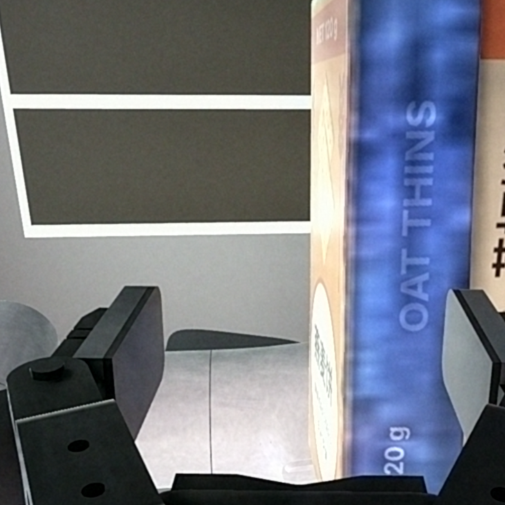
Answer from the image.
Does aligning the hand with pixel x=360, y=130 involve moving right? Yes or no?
yes
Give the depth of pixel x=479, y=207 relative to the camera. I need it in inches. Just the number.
9
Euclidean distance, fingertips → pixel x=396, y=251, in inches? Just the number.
3
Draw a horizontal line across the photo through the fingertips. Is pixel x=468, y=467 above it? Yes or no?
no
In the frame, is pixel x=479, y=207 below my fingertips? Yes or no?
no
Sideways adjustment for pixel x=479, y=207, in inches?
2 to the right
